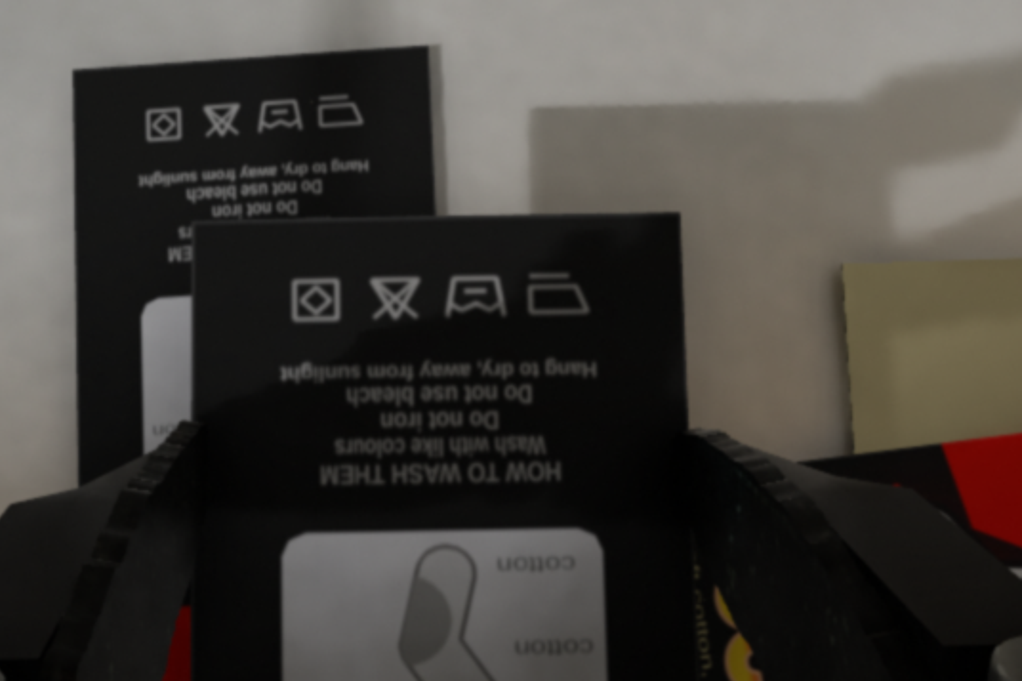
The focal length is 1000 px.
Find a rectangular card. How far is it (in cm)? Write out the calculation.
Location: (939, 344)
Endpoints: (976, 259), (982, 436)
Span in the image = sqrt((982 - 976)^2 + (436 - 259)^2) = 177 px
True span: about 3.2 cm
Distance = focal length * true span / span in the image = 1000 * 3.2 / 177 = 18.1 cm
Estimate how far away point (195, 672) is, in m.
0.127
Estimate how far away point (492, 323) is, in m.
0.131
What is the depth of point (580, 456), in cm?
12.9
